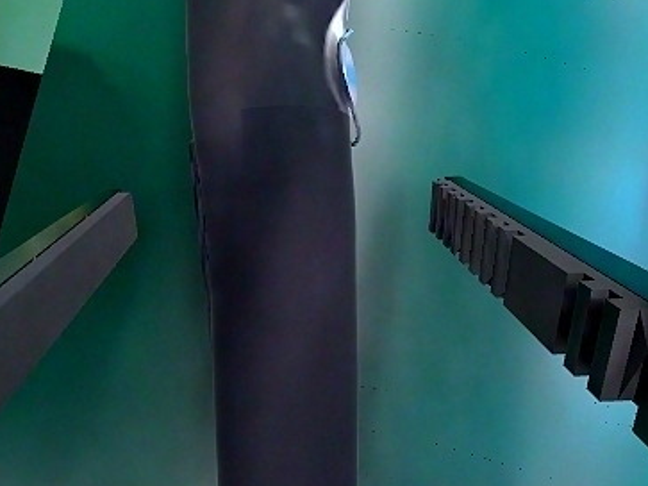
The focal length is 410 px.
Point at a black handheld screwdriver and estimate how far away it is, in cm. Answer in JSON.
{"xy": [254, 254], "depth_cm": 9.0}
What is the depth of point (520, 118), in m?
0.129
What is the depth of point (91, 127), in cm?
13.0
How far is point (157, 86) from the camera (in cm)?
13.1
